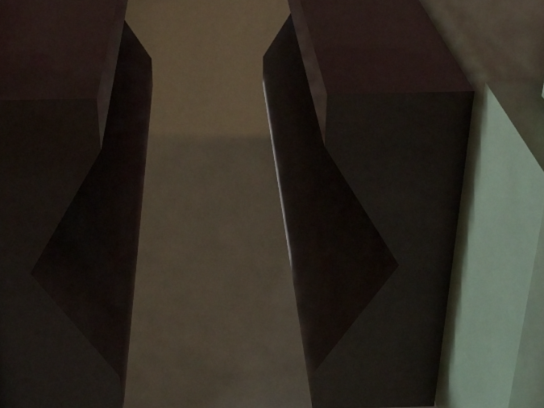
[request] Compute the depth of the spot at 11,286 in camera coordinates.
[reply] 5.3 cm
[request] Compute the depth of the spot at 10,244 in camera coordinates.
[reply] 5.2 cm
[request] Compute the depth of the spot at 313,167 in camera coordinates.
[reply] 7.3 cm
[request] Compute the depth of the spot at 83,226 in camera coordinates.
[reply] 6.3 cm
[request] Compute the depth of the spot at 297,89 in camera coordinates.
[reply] 8.5 cm
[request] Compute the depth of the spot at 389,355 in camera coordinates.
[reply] 5.8 cm
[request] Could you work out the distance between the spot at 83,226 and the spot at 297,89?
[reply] 2.9 cm
